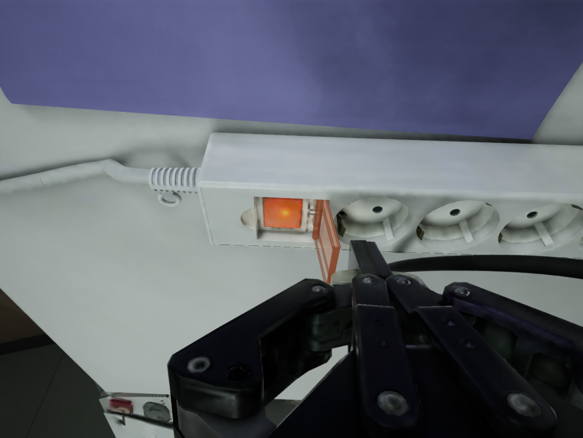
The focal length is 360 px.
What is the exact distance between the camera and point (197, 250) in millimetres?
263

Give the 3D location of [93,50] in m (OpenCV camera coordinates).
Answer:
(-0.085, -0.073, 0.155)

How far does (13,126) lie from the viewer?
0.186 m

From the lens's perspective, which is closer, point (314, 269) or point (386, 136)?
point (386, 136)

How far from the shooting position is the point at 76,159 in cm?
20.2

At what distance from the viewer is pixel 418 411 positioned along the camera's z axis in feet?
0.225

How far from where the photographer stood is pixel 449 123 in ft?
0.581

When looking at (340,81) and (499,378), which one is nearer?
(499,378)

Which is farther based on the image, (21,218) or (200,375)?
(21,218)

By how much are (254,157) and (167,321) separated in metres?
0.244

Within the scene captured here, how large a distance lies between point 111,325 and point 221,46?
31.4 cm

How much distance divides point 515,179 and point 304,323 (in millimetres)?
120

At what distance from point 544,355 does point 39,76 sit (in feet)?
0.738

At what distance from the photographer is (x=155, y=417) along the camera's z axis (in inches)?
44.50

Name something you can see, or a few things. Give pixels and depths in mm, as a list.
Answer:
- black power cord (499, 263): 130 mm
- power cable (86, 171): 199 mm

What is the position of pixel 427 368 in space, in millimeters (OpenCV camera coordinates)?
(34, 37, 89)

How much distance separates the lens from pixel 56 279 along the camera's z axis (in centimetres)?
29.7

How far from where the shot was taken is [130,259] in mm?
273
